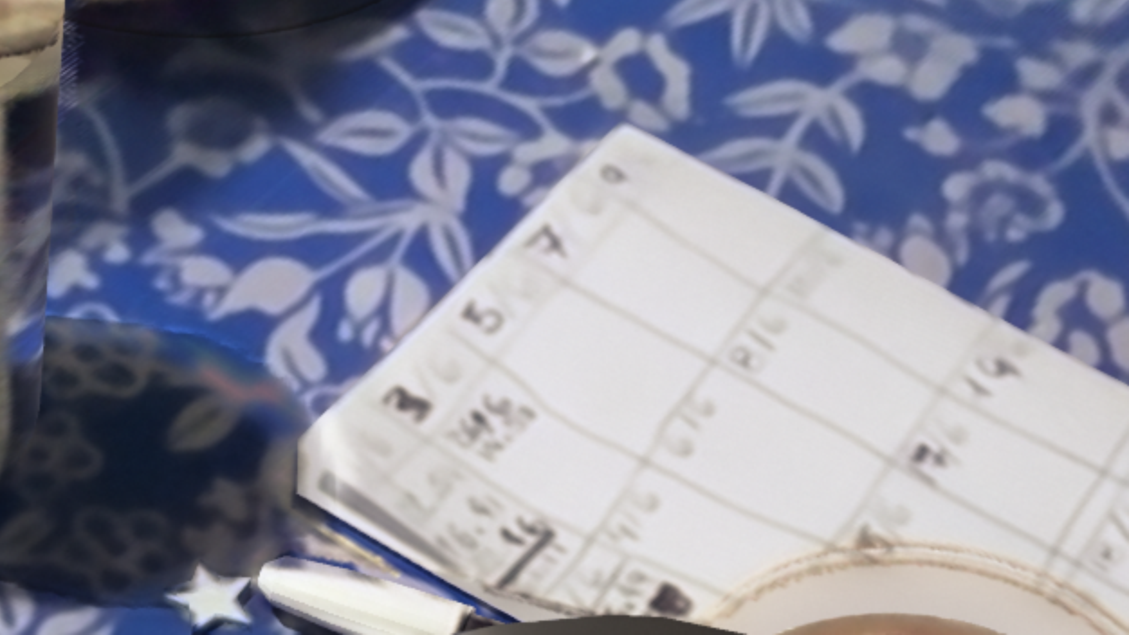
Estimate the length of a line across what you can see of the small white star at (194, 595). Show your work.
Actual size ≈ 1.3 cm
Endpoints: (164, 592), (239, 601)
Size in pixels = √((239 - 164)² + (601 - 592)²) = 76 px
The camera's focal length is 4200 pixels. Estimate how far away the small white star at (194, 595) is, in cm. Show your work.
Depth = focal length × actual size / size in pixels = 4200 × 1.3 / 76 = 71.8 cm
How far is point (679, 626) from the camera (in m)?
0.223
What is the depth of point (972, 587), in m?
0.700
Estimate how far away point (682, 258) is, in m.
0.751
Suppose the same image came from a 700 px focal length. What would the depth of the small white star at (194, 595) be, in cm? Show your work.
Depth = focal length × actual size / size in pixels = 700 × 1.3 / 76 = 12.0 cm
